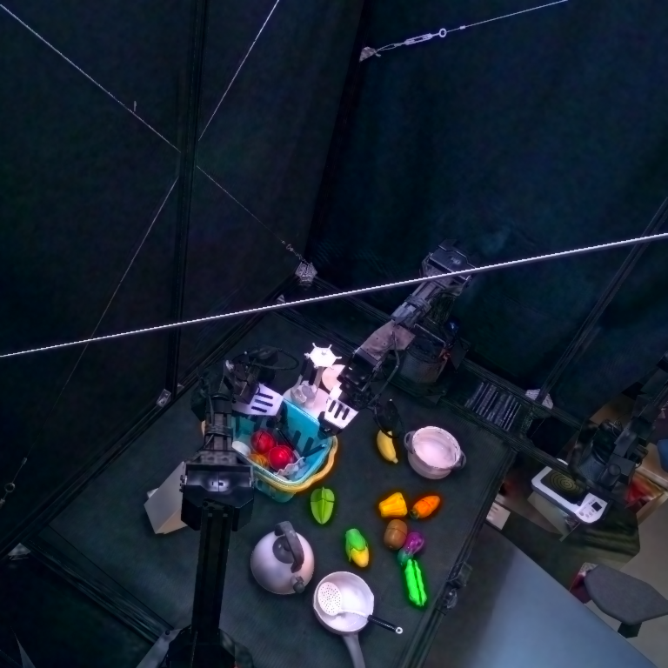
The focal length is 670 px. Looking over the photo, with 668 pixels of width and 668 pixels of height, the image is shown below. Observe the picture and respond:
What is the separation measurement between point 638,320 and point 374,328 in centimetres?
67.5

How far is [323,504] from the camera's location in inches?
55.53

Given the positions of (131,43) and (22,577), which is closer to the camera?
(131,43)

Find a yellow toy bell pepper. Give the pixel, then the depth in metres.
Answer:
(395, 508), 1.448 metres

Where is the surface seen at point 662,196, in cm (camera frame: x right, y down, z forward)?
(68.3, -28.7, 139.9)

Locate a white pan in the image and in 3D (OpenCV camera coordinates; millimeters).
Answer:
(356, 590), at (44, 507, 1333)

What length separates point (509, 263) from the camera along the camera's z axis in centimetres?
24.8

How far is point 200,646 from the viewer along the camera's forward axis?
3.286 ft

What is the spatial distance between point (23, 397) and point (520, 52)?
1136 mm

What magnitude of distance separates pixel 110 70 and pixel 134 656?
3.133 feet

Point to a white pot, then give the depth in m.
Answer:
(424,450), 1.617 m

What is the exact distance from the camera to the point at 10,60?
0.731 meters

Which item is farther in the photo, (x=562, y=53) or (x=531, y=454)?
(x=531, y=454)

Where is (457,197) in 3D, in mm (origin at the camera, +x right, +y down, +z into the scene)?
(302, -336, 1651)

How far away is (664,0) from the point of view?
1.198 m

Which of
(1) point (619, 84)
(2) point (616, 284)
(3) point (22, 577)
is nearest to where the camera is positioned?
(3) point (22, 577)

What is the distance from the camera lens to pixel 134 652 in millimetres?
1177

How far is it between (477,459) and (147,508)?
0.782 metres

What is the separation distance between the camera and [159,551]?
51.59 inches

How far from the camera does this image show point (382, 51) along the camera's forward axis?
1.493m
